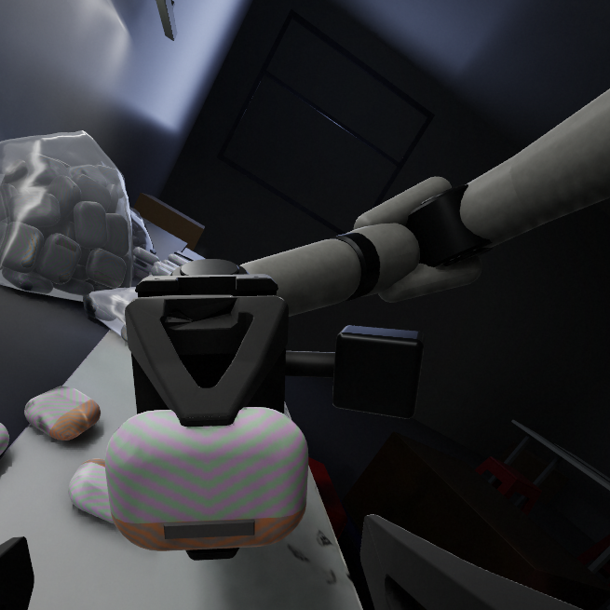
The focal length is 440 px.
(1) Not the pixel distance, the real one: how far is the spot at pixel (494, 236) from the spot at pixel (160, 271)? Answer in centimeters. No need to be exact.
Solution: 60
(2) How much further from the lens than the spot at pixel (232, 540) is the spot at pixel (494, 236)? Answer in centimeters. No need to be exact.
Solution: 35
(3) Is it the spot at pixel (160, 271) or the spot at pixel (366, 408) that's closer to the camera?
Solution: spot at pixel (366, 408)
